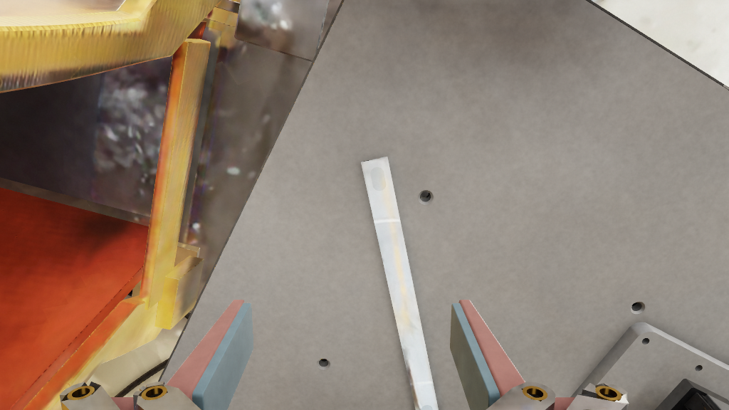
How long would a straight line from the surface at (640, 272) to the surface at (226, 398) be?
~39.4cm
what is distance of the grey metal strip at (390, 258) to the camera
~42.4cm
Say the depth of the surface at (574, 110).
~38.3cm
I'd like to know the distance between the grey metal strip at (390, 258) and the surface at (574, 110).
~18.8cm
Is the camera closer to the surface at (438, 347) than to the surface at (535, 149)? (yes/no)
No
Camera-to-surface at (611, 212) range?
~41.2cm
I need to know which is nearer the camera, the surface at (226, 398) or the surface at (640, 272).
The surface at (226, 398)
